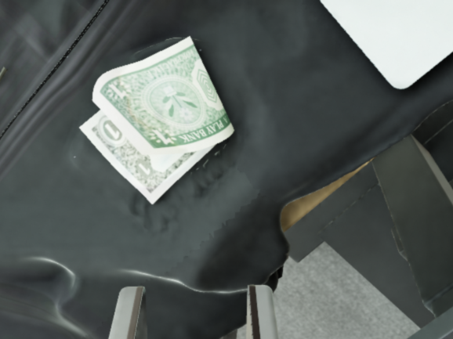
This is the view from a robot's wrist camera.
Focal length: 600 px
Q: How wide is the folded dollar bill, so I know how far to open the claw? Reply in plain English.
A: 8.8 cm or so.
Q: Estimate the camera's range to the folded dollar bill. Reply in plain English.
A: Roughly 34.8 cm.
